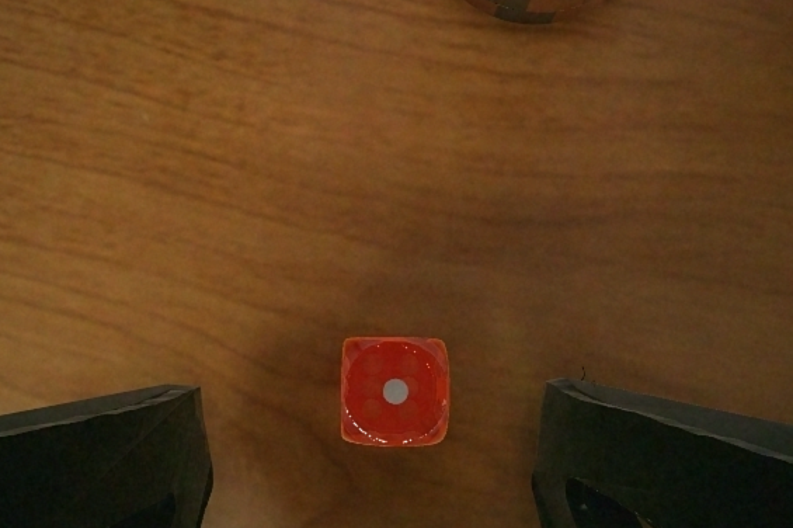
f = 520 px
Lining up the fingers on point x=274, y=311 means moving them 1.7 cm left and 1.1 cm up.
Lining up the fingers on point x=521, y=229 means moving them 2.7 cm right and 2.4 cm up.
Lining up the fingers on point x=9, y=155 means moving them 6.5 cm left and 3.6 cm up.
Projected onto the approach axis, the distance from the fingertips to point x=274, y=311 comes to 2.0 cm.
